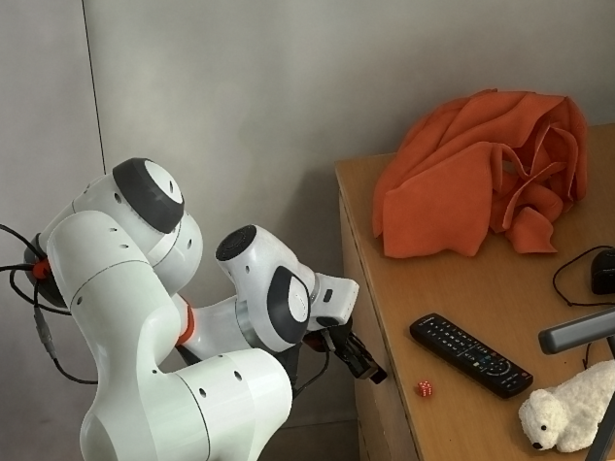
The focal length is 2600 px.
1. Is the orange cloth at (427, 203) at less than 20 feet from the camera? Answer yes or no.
yes
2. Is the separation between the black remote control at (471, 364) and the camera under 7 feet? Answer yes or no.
no
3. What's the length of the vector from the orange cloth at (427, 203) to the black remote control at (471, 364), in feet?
They're about 1.1 feet apart.
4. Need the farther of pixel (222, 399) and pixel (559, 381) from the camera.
Probably pixel (559, 381).
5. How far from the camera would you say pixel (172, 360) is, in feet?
Approximately 14.3 feet.
